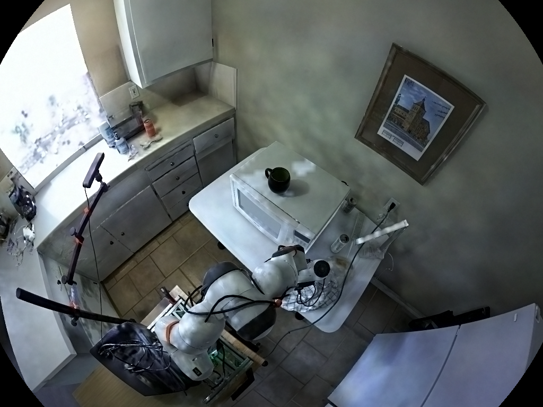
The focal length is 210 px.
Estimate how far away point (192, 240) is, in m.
1.925
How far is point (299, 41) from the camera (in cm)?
87.1
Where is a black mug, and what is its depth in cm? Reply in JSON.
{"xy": [281, 182], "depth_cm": 91.5}
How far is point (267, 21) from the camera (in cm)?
87.5
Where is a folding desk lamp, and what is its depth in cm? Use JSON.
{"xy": [401, 224], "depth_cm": 91.2}
